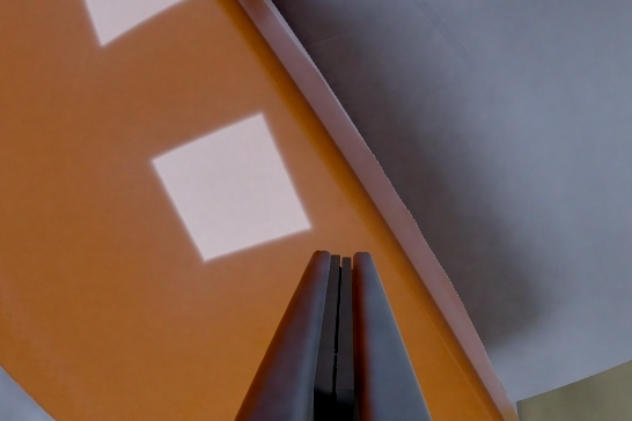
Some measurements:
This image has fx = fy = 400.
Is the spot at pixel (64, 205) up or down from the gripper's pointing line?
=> up
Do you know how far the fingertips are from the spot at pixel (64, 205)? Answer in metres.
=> 0.121 m
